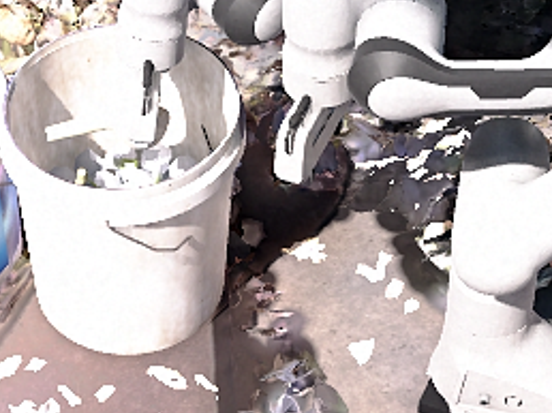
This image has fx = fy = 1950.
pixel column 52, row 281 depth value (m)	2.6
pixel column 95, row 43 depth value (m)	2.6
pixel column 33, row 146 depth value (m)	2.6
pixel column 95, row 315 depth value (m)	2.6
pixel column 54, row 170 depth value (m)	2.7
